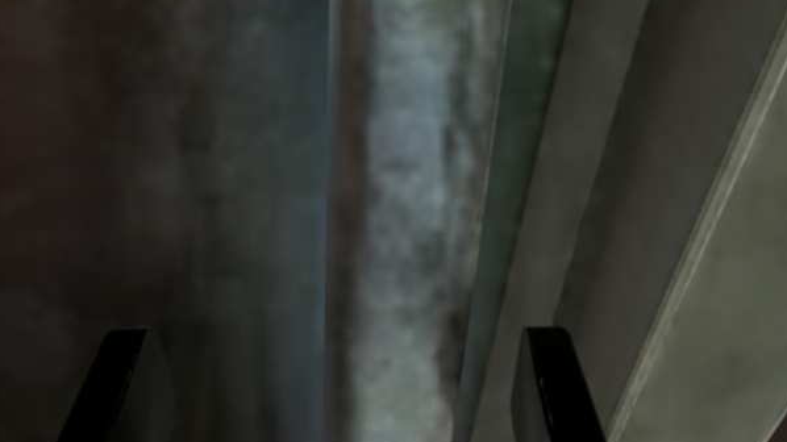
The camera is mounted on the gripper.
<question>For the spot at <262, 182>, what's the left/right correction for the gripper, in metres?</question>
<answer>left by 0.015 metres</answer>
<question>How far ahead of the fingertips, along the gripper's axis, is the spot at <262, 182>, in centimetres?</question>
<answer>2.5 centimetres</answer>
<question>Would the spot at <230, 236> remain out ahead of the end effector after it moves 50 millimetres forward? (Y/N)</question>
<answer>N</answer>
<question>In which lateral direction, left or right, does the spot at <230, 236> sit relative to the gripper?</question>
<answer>left</answer>
